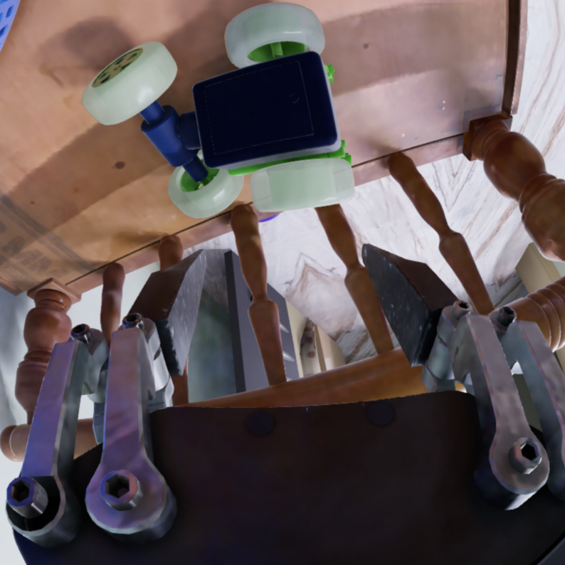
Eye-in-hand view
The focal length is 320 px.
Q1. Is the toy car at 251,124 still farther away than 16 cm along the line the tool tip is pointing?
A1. no

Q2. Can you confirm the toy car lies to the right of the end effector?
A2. no

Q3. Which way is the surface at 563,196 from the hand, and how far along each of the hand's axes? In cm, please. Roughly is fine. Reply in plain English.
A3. 30 cm to the right, 3 cm up and 10 cm forward in the hand's frame.

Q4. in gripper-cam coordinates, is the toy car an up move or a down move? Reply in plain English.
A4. Up, in the image.

